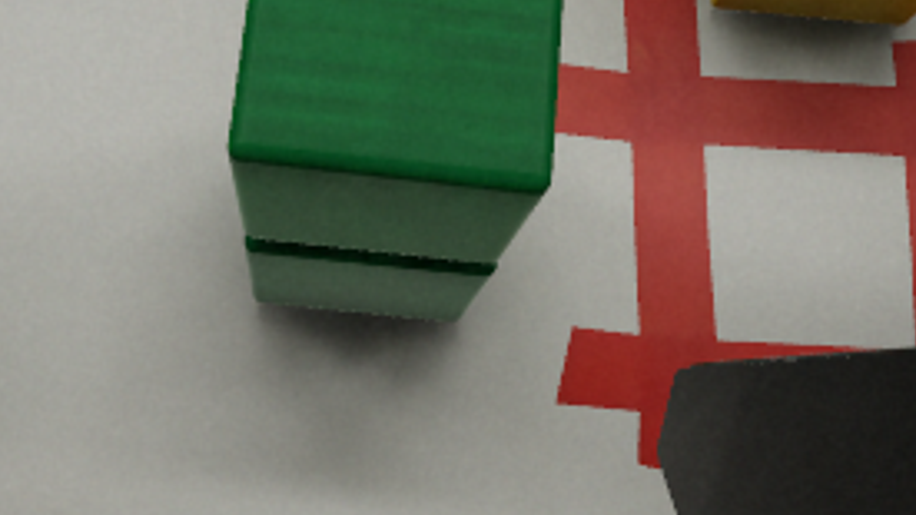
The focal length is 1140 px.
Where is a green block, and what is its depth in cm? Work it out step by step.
Position in the image: (346, 117)
Endpoints: (239, 53), (557, 86)
Size in the image = sqrt((557 - 239)^2 + (86 - 53)^2) = 320 px
Real size ≈ 4.9 cm
Depth = focal length * real size / size in the image = 1140 * 4.9 / 320 = 17.5 cm
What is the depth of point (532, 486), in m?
0.258
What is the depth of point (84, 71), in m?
0.283
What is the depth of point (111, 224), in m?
0.274
